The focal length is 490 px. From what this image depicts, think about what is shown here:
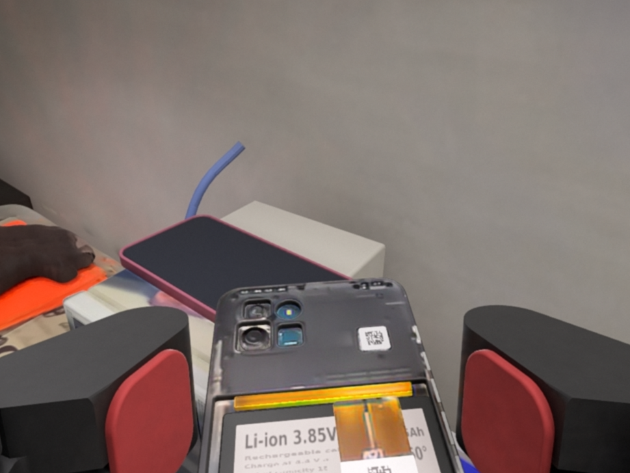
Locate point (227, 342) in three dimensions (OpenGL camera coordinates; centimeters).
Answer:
(-3.1, -3.7, -17.3)

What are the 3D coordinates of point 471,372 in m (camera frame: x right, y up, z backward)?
(0.041, -0.036, -0.128)

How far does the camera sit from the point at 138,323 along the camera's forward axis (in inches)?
5.39

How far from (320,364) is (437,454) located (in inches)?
1.80

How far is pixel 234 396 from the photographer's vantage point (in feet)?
0.513

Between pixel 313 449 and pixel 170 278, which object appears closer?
pixel 313 449

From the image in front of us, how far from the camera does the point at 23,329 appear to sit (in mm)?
505

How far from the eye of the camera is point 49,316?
1.723ft

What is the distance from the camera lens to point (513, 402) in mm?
112

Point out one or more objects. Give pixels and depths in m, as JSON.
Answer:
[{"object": "dark gloves", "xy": [31, 241], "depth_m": 0.557}]

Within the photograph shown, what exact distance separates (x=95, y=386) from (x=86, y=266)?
513 millimetres

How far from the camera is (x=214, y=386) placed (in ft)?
0.522

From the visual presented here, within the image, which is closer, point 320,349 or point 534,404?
point 534,404

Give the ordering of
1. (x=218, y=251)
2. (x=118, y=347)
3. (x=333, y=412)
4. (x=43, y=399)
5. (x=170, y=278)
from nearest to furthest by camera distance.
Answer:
(x=43, y=399) < (x=118, y=347) < (x=333, y=412) < (x=170, y=278) < (x=218, y=251)

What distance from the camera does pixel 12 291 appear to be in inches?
21.12

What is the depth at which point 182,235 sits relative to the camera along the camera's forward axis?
0.338 m

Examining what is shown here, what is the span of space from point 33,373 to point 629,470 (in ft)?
0.429
